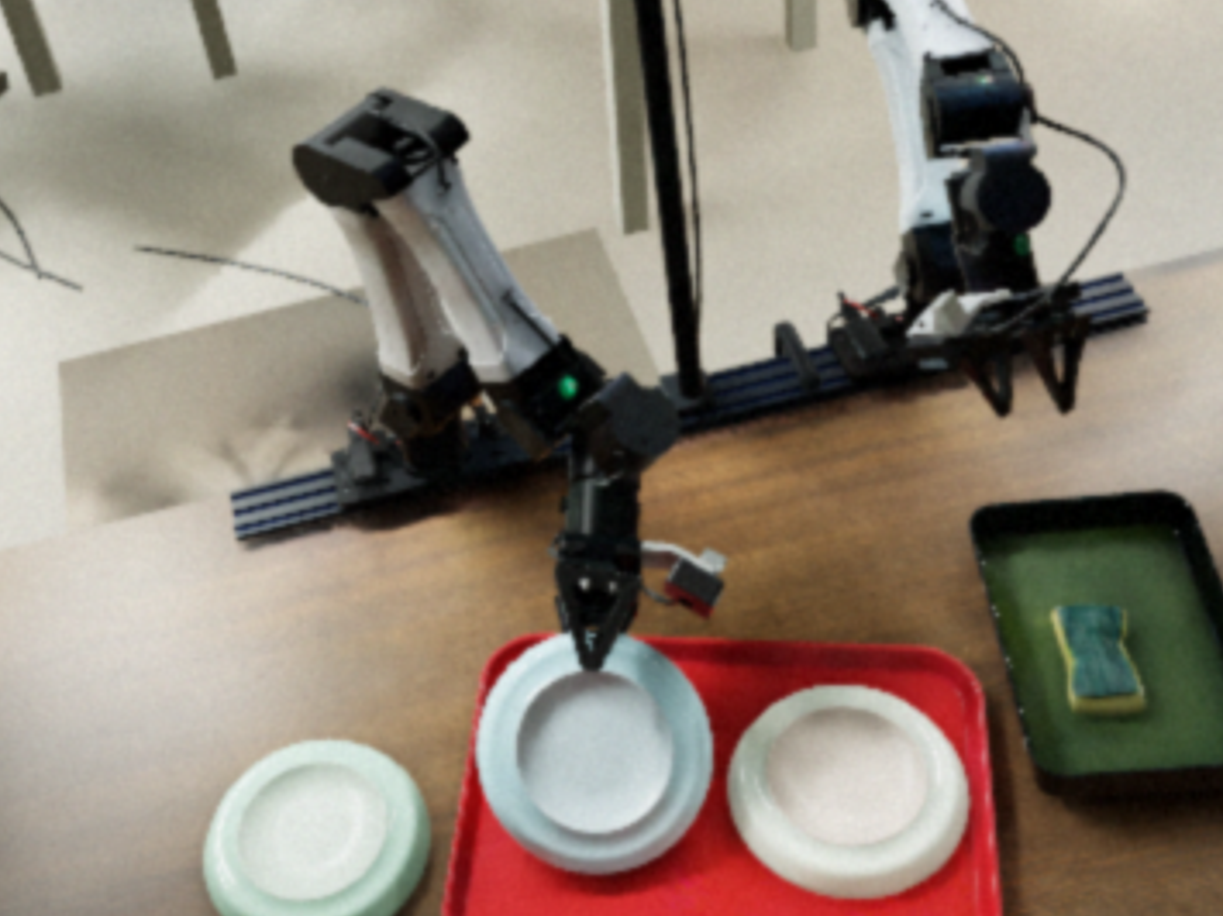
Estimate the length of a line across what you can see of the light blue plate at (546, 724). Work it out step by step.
Physical size ≈ 18.0 cm
Opposite edges: (478, 754), (712, 754)
Size in pixels = 712 − 478 = 234 px
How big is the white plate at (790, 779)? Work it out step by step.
Physical size ≈ 18.1 cm
Opposite edges: (726, 792), (967, 792)
Size in pixels = 967 − 726 = 241 px
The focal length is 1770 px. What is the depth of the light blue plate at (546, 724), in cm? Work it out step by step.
Depth = focal length × physical size ÷ size in pixels = 1770 × 18.0 ÷ 234 = 136.2 cm
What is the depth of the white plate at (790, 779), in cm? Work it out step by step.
Depth = focal length × physical size ÷ size in pixels = 1770 × 18.1 ÷ 241 = 132.9 cm
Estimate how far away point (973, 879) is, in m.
1.315
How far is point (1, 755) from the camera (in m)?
1.530
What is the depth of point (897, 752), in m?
1.378
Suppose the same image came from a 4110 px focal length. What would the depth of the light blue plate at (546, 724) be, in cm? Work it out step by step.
Depth = focal length × physical size ÷ size in pixels = 4110 × 18.0 ÷ 234 = 316.2 cm
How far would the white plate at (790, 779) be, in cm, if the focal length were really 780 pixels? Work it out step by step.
Depth = focal length × physical size ÷ size in pixels = 780 × 18.1 ÷ 241 = 58.6 cm
